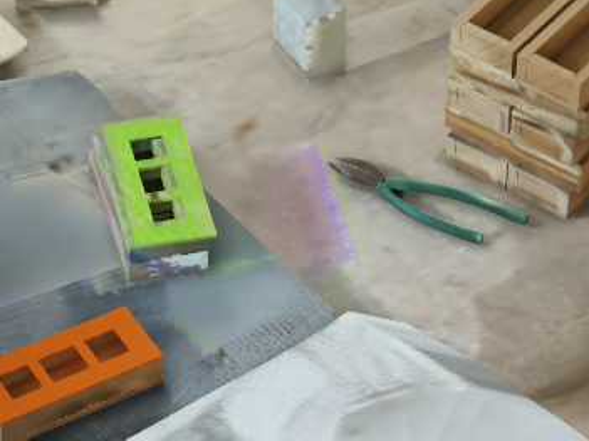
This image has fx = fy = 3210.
Question: What's the green face plate near (173,228)'s width? Report lengths in centimetres. Digits only.
Answer: 8

Question: I want to know how far the green handled pliers near (364,173) is from the green face plate near (173,228). Report lengths in centimetres. Digits only.
Answer: 27

Question: i need the depth for the green handled pliers near (364,173)
Report lengths in centimetres. Digits only.
Answer: 354

